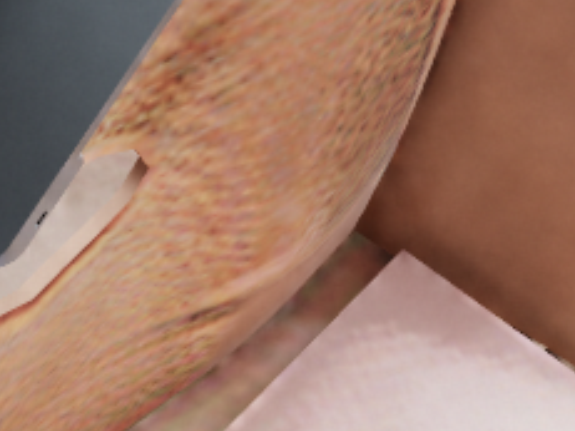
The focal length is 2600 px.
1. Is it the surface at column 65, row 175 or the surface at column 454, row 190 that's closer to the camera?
the surface at column 65, row 175
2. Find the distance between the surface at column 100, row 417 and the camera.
679mm
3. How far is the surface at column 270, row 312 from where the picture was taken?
719mm
